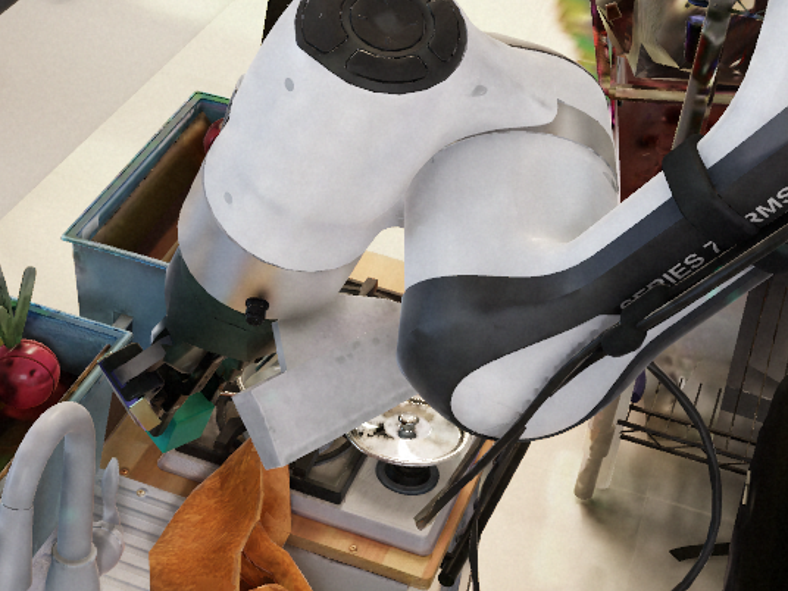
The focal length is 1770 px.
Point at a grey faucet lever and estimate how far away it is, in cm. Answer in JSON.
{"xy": [106, 562], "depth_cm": 121.9}
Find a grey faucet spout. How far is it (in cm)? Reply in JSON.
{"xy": [11, 528], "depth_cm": 106.4}
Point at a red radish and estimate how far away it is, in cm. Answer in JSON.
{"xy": [15, 362], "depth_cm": 120.3}
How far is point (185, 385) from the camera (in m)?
0.94
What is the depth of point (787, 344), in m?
2.56
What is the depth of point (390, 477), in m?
1.37
